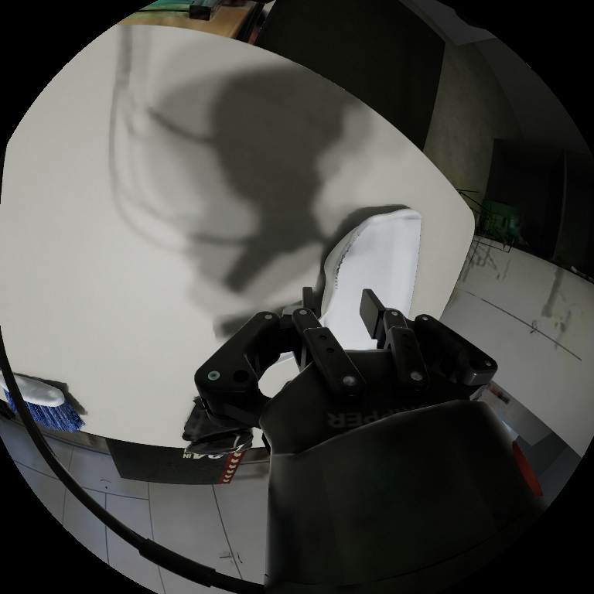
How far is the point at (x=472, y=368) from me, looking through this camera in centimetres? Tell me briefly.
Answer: 7.5 centimeters, roughly.
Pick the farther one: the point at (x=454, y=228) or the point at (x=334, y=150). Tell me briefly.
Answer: The point at (x=454, y=228) is deeper.
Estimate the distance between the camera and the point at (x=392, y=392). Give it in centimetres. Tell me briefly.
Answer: That's 7.2 centimeters.
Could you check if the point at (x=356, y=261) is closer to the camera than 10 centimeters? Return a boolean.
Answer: false
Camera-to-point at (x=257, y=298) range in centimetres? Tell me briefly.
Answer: The camera is 25.7 centimeters from the point at (x=257, y=298).
